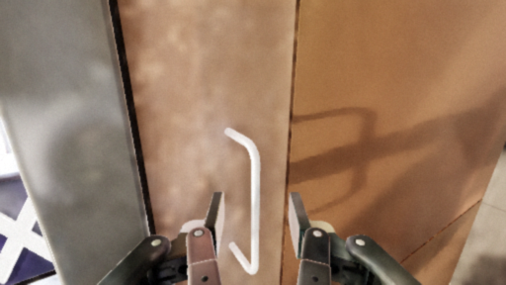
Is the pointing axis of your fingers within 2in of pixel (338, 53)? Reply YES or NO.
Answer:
NO
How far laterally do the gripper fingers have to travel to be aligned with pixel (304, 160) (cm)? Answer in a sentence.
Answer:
To be in line with pixel (304, 160), the fingertips should slide 4.3cm right.
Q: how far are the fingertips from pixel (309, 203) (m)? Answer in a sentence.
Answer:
From the fingertips, the distance to pixel (309, 203) comes to 0.088m.
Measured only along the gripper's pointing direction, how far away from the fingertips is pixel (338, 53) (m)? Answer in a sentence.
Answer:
The axial distance from the jaws to pixel (338, 53) is 0.065m.
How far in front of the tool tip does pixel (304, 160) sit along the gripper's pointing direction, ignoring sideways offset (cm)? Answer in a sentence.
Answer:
Depth-wise, along the approach, pixel (304, 160) lies in front of the fingers by 5.2cm.
